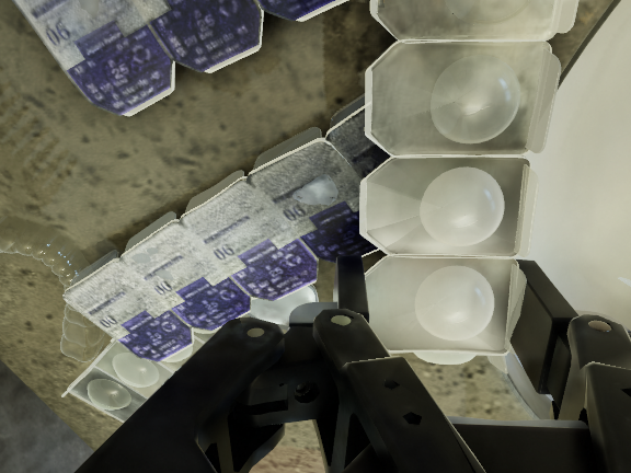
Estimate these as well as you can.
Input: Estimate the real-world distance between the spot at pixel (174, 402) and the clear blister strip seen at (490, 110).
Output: 0.097 meters
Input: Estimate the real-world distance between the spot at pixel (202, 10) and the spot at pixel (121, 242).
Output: 0.099 meters
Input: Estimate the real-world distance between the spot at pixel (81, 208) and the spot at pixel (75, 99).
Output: 0.044 meters
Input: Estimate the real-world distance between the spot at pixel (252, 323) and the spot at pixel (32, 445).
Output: 0.220 meters
